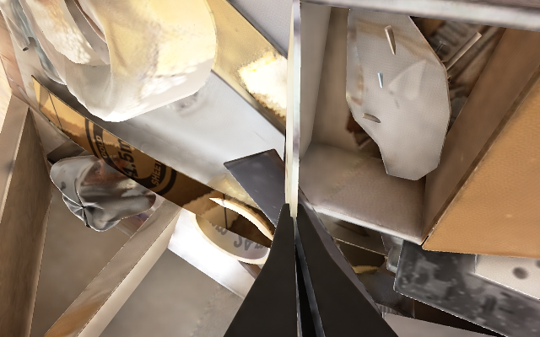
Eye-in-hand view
Measure the gap from the fingertips to the long gold strip located at (186, 188). Reply in plain English. The gap from the gripper tips to the long gold strip located at (186, 188) is around 0.192 m.
How far must the jaws travel forward to reach the level of the translucent whitish ring located at (140, 72)? Reply in plain English. Looking down the gripper's axis, the fingertips are behind the translucent whitish ring located at (140, 72) by 0.105 m.
How far are the tips of the gripper jaws from the large white shard located at (403, 102)? Reply in plain English. From the fingertips, the distance to the large white shard located at (403, 102) comes to 0.098 m.
Say whether the arm needs to shift left or right to align with the translucent whitish ring located at (140, 72). Reply in plain English. Measured against the claw, the translucent whitish ring located at (140, 72) lies left.
